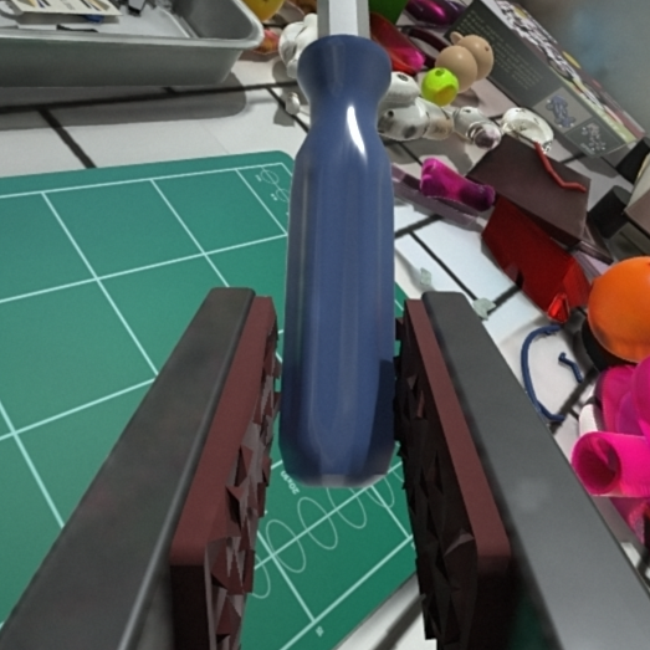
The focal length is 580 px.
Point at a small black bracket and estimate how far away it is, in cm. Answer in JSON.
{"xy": [136, 0], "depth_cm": 36.5}
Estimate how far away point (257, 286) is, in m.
0.27
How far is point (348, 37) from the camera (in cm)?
8.0
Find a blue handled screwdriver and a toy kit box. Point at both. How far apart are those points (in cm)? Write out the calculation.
Blue handled screwdriver: pixel (351, 182), depth ≈ 7.5 cm
Toy kit box: pixel (530, 73), depth ≈ 59.7 cm
Offset across the image ≈ 28.6 cm
Depth offset = 59.7 - 7.5 = 52.2 cm
Straight-line distance = √(offset across the image² + depth offset²) = √(28.6² + 52.2²) = 59.5 cm
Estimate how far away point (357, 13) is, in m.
0.09
